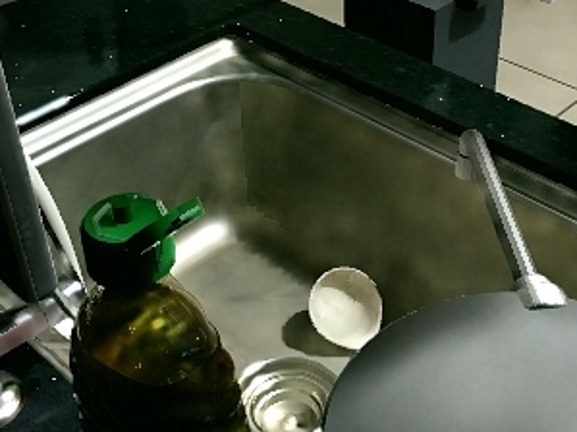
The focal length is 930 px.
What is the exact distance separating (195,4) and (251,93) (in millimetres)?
141

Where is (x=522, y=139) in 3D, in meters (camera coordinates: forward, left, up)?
(0.826, -0.210, 0.068)

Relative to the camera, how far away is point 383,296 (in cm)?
98.6

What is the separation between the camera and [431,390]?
0.963 ft

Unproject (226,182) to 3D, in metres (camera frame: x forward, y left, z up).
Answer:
(1.067, 0.069, 0.039)

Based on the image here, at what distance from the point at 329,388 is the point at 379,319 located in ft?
0.280

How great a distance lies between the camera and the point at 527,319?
0.315 metres

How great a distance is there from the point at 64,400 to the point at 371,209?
434 mm

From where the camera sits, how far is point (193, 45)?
100.1 cm

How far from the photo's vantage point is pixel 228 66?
1.006 metres

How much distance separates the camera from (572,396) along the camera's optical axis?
288 millimetres

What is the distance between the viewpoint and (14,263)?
0.209 m

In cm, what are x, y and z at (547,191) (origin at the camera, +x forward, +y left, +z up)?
(80.0, -22.5, 2.1)

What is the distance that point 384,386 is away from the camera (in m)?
0.296

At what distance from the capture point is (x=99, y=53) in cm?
98.1
